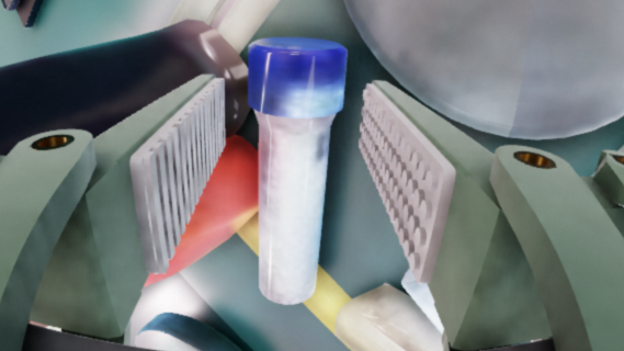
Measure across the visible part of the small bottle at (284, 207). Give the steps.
Real size ≈ 2.5 cm
Edge pixels: (259, 206), (323, 210)
Apparent size = √((323 − 259)² + (210 − 206)²) = 64 px
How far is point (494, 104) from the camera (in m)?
0.106
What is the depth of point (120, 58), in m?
0.139
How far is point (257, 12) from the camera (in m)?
0.152
